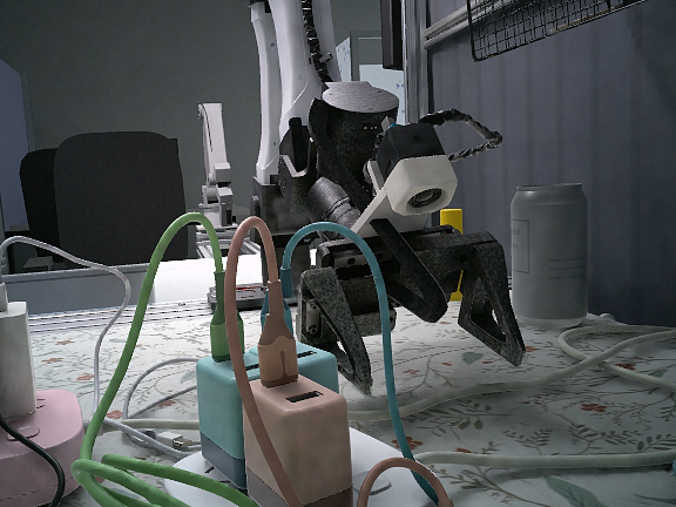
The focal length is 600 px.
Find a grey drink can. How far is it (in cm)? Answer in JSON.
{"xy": [543, 224], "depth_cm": 54.3}
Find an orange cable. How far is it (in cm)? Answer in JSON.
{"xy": [262, 438], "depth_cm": 16.4}
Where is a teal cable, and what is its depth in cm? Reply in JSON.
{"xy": [384, 313], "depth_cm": 24.5}
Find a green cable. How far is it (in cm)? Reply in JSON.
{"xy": [85, 468], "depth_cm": 16.9}
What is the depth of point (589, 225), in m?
0.670
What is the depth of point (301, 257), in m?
0.730
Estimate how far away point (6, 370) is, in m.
0.326
